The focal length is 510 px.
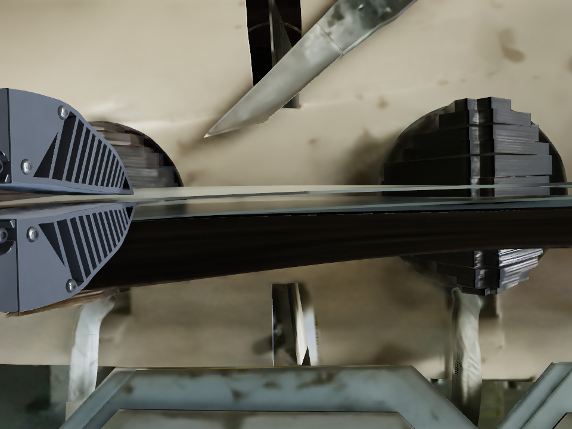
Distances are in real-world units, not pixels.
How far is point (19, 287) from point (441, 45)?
0.217 metres

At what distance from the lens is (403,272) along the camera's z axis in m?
0.267

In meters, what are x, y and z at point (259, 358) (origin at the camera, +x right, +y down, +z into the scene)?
(-0.015, 0.081, 0.288)

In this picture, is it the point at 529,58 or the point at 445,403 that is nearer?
the point at 445,403

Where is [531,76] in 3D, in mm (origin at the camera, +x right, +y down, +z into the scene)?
(122, -68, 247)

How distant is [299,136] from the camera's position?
27.0 cm

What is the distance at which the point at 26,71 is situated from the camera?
0.295 metres

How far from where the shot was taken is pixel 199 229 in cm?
20.0

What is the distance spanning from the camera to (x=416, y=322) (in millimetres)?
268

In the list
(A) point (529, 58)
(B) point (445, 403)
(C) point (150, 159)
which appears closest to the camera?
(B) point (445, 403)

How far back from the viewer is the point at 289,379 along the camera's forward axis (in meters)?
0.233

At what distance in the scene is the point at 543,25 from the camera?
245 millimetres

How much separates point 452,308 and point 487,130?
3.78 inches

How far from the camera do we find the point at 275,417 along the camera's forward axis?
23.0 cm

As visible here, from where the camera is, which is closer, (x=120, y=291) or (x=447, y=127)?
(x=447, y=127)

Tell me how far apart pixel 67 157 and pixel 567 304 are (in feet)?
0.782

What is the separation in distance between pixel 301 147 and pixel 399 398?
13.3cm
